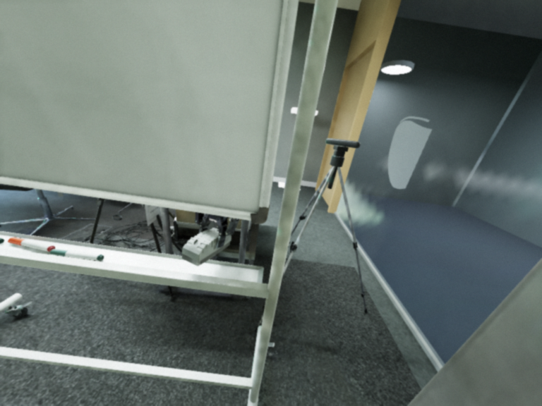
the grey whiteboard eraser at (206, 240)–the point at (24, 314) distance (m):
1.292
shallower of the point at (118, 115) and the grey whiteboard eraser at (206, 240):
point at (118, 115)
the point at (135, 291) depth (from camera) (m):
1.132
